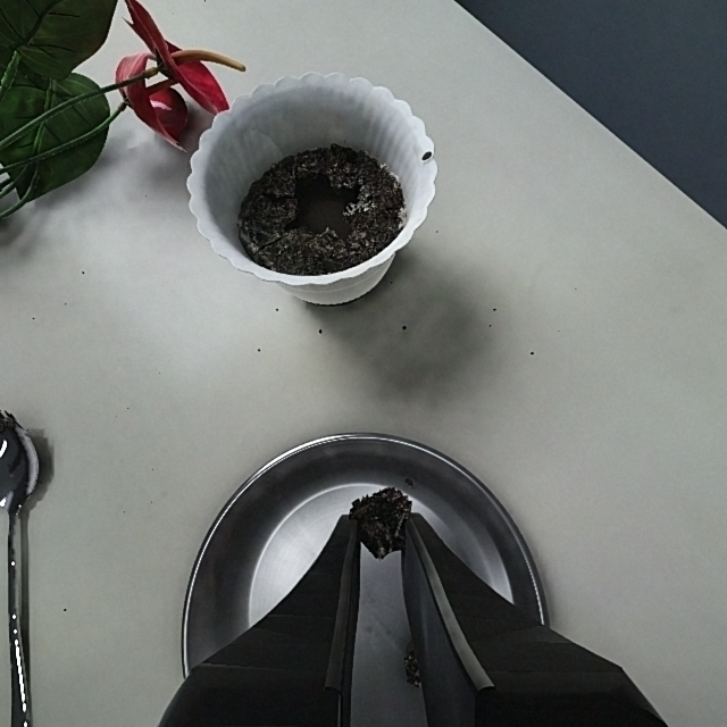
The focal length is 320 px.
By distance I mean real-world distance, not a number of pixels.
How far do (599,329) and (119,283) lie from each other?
356 mm

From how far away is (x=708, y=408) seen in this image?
0.208 m

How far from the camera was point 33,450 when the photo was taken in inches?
8.20

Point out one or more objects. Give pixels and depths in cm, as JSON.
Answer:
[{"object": "white pot", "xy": [266, 132], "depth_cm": 18.2}, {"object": "artificial anthurium plant", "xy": [39, 94], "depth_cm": 23.8}, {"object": "soil clod", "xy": [379, 534], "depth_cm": 9.7}, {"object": "spoon", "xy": [25, 476], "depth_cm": 21.2}]

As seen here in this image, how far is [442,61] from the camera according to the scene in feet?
0.917

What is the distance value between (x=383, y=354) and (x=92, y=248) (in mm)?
246

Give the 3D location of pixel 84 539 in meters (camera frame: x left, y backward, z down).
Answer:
(0.180, -0.204, 0.113)

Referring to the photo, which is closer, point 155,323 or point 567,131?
point 155,323

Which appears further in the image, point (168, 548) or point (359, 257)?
point (168, 548)

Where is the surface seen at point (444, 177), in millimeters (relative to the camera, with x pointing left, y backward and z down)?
(-65, -254, -149)

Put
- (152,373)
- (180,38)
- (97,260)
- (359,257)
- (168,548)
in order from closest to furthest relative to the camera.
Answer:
(359,257), (168,548), (152,373), (97,260), (180,38)

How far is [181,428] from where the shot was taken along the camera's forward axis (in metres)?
0.218

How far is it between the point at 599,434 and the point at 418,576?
0.188 meters

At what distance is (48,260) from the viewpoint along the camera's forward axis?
0.250 m

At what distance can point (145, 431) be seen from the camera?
0.218m

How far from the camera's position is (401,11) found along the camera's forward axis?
11.58 inches

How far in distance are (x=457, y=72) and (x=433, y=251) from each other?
17.6 centimetres

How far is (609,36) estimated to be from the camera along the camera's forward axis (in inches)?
18.39
